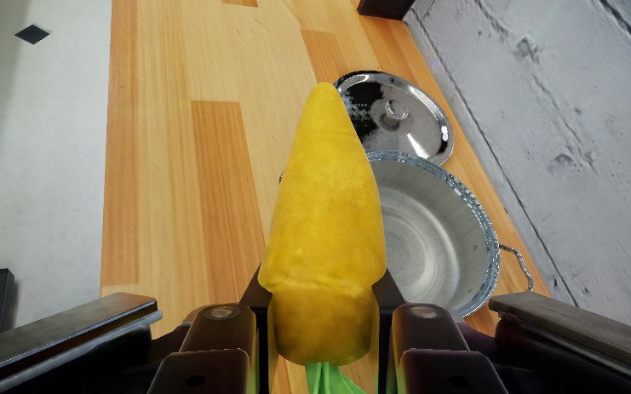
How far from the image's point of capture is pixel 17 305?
0.673m

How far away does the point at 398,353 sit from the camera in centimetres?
6.5

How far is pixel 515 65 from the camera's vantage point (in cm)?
26.8

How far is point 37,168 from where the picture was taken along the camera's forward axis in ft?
2.664

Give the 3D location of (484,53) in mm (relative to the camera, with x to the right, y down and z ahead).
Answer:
(122, -104, 293)

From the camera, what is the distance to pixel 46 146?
84.4 cm

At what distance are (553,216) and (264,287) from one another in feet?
0.703

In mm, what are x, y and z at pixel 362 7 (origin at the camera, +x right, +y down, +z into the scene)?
(42, -169, 359)

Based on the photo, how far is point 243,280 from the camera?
0.200 meters

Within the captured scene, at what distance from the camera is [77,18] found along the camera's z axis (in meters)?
1.073

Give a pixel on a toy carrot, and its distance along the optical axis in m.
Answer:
[326, 178], 0.117 m

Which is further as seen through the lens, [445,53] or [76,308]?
[445,53]

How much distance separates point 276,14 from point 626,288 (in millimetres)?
301

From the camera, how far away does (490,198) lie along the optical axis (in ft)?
0.917

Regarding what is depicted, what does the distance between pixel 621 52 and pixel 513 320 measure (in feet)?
0.677

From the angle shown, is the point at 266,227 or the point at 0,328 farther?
the point at 0,328

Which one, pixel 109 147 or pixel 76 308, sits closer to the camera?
pixel 76 308

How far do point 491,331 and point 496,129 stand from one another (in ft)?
0.456
